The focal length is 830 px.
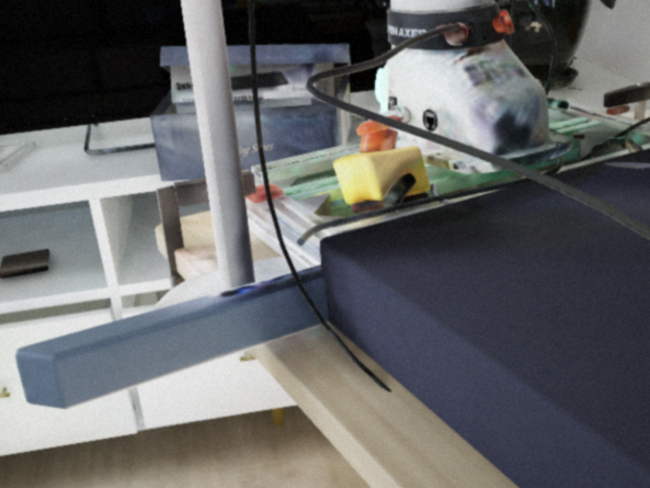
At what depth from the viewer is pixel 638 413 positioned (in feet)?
1.399

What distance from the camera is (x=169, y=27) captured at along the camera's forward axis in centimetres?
160.6

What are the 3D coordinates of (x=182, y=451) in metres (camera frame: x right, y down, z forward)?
(-0.295, 0.428, 1.723)

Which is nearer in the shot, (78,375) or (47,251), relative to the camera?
(78,375)

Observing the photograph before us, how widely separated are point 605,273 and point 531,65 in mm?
1209

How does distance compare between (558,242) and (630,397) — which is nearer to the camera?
(630,397)

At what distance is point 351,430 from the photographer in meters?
0.552

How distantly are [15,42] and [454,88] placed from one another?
1.053m

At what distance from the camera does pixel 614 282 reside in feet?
1.837

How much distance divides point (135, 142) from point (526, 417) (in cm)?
131.0

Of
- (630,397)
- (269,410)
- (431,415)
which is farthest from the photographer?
(269,410)

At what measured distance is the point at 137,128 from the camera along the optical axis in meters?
1.730

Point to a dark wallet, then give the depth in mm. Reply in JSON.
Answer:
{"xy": [38, 257], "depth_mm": 1639}

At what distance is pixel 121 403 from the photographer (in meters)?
1.576

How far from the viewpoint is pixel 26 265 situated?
1.605 meters

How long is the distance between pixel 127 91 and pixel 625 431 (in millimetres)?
1391

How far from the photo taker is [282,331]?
2.175 ft

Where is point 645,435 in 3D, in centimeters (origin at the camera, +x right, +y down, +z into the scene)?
(15.8, 9.5, 41.0)
